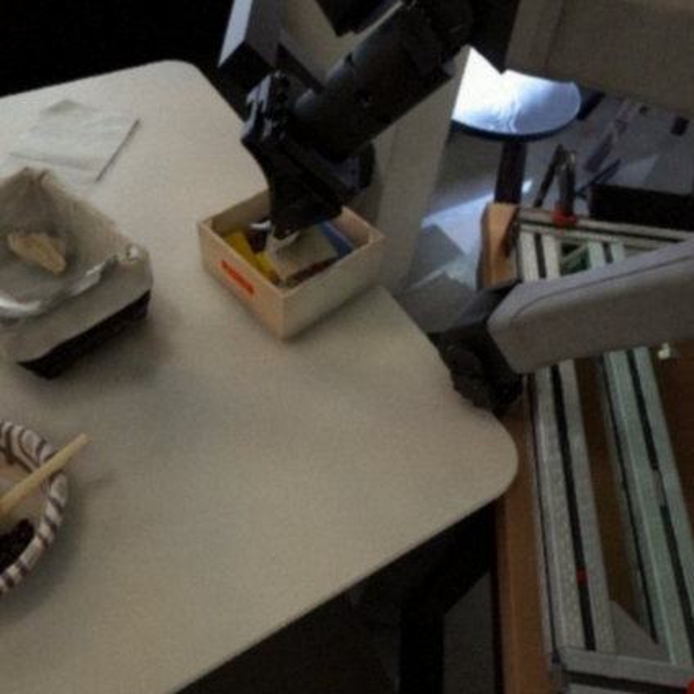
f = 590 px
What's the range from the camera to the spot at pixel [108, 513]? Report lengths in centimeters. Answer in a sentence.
The estimated depth of the spot at pixel [108, 513] from the camera is 45.0 centimeters.
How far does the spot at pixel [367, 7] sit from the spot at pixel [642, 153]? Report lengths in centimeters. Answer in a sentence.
A straight line from the spot at pixel [642, 153] to the spot at pixel [367, 7] would be 202.9 centimeters long.
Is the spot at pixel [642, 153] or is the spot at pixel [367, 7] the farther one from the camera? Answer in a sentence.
Of the two, the spot at pixel [642, 153] and the spot at pixel [367, 7], the farther is the spot at pixel [642, 153].
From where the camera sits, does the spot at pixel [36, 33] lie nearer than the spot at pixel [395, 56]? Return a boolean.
false
